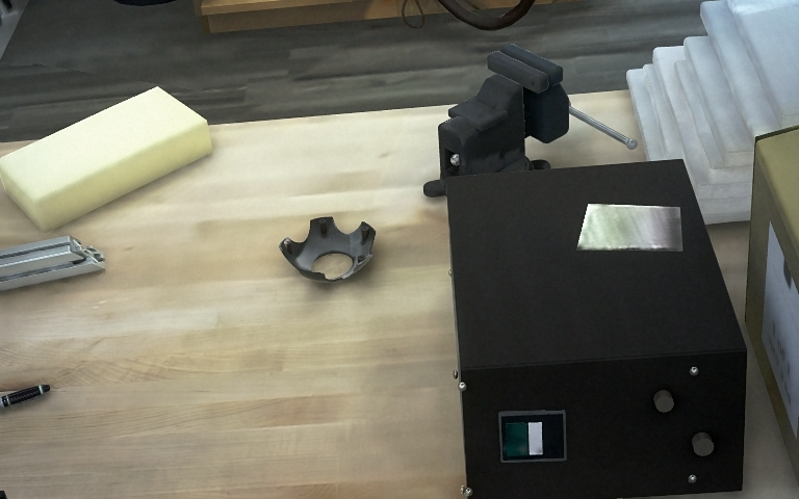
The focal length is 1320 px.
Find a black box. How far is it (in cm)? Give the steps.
Position in the image: (553, 358)
Edges: (455, 341), (738, 323)
Size in the image = √((738 - 455)² + (341 - 323)²) = 284 px
Physical size ≈ 25.9 cm
Depth = focal length × physical size / size in the image = 1320 × 25.9 / 284 = 120.4 cm
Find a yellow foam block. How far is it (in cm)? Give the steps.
Position in the image: (110, 147)
Edges: (13, 200), (194, 112)
Size in the image = √((194 - 13)² + (200 - 112)²) = 201 px
Physical size ≈ 26.6 cm
Depth = focal length × physical size / size in the image = 1320 × 26.6 / 201 = 174.7 cm
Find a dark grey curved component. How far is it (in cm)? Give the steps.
Position in the image: (355, 243)
Edges: (298, 270), (366, 223)
Size in the image = √((366 - 298)² + (270 - 223)²) = 83 px
Physical size ≈ 10.0 cm
Depth = focal length × physical size / size in the image = 1320 × 10.0 / 83 = 159.0 cm
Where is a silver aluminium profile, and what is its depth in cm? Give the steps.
Position in the image: (48, 254)
Edges: (45, 240), (54, 279)
Size in the image = √((54 - 45)² + (279 - 240)²) = 40 px
Physical size ≈ 4.9 cm
Depth = focal length × physical size / size in the image = 1320 × 4.9 / 40 = 161.7 cm
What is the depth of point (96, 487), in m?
1.321
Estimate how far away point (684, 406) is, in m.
1.196
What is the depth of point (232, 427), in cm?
137.0
